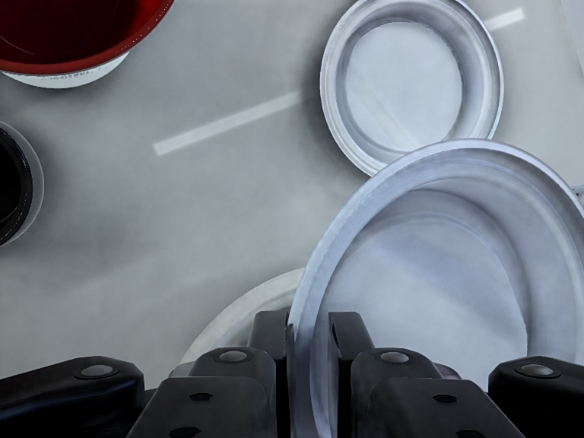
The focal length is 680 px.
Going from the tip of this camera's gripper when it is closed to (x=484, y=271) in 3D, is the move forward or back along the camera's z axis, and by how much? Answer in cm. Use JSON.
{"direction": "forward", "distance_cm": 2.7}

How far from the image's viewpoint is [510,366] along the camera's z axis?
9.4cm

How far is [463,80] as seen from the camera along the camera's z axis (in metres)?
0.346

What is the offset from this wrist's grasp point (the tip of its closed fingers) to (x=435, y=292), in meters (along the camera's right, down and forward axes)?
(0.031, -0.013, 0.017)

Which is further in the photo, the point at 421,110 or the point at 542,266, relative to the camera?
the point at 421,110

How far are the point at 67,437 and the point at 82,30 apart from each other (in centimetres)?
23.4

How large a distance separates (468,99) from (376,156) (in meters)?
0.056

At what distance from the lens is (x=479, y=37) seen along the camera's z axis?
331 mm

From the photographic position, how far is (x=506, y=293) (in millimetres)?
174

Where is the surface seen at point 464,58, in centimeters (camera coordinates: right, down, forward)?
(8.6, -8.0, 34.1)

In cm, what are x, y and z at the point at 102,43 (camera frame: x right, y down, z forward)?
(-8.0, -7.4, 28.9)

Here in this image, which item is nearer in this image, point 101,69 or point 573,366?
point 573,366

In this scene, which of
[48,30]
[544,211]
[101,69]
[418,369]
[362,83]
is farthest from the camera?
[362,83]

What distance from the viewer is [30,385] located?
87mm

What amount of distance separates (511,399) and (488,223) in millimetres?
89

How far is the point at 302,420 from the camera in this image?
0.438 ft

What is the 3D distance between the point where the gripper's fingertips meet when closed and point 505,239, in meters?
0.066

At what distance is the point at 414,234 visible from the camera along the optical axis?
6.28 inches

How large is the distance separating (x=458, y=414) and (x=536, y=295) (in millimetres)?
124

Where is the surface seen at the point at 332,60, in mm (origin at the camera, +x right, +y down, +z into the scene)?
(19, -72, 311)

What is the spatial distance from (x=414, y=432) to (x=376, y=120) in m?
0.283

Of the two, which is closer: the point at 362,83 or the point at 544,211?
the point at 544,211

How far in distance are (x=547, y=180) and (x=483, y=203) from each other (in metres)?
0.016

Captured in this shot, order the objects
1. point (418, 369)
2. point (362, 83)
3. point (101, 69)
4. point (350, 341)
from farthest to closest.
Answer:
1. point (362, 83)
2. point (101, 69)
3. point (350, 341)
4. point (418, 369)

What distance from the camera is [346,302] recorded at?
0.149 meters

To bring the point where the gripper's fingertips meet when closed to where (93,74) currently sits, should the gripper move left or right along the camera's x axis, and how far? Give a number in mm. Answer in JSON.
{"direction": "left", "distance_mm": 77}

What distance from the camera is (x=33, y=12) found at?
282 millimetres
